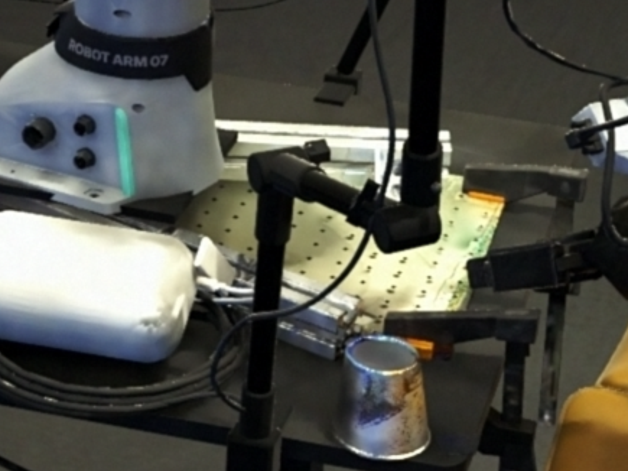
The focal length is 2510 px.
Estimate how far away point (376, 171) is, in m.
2.170
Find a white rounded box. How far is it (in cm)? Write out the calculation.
Position in the image: (113, 309)
Edge pixels: (96, 353), (113, 226)
Span in pixels = √((113 - 96)² + (353 - 226)²) = 128 px
Real span ≈ 9.7 cm
Distance = focal length × real span / span in pixels = 2510 × 9.7 / 128 = 190.2 cm
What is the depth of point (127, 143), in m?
2.021
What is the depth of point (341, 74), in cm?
238.1
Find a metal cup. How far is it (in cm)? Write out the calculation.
Position in the image: (373, 402)
Edge pixels: (381, 335), (381, 460)
Span in pixels = 460 - 335 = 125 px
Real span ≈ 9.4 cm
Distance = focal length × real span / span in pixels = 2510 × 9.4 / 125 = 188.8 cm
